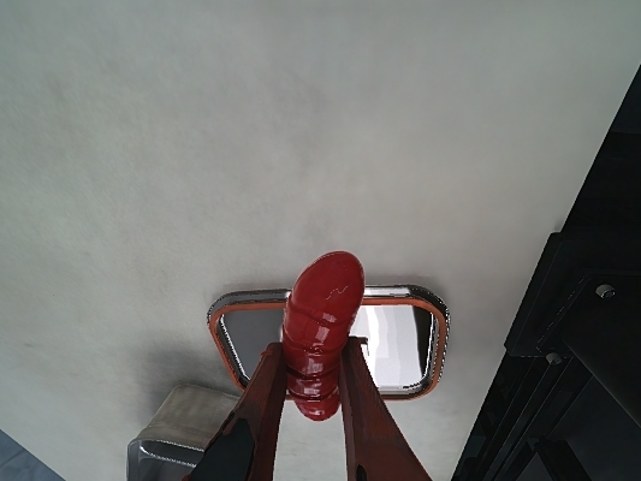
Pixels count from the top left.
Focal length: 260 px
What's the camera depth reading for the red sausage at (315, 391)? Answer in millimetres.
109
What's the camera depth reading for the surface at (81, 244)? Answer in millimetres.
227
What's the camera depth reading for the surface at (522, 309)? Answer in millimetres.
218
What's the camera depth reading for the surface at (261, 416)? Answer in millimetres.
82
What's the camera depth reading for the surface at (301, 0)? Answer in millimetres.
136
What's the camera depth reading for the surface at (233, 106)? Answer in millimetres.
163
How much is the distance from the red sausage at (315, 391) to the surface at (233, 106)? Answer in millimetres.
166
